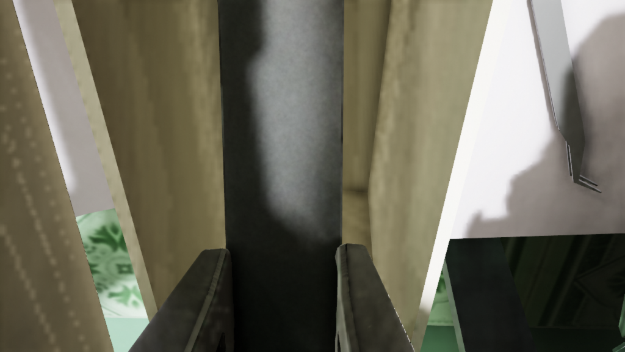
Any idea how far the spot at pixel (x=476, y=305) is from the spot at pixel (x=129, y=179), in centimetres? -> 32.7 centimetres
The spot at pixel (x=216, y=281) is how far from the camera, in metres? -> 0.090 metres
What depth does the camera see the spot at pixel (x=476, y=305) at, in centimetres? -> 37.8 centimetres
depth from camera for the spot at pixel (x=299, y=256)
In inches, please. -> 4.1 inches
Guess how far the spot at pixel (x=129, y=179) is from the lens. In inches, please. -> 3.7 inches
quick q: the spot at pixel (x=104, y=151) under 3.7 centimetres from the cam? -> no
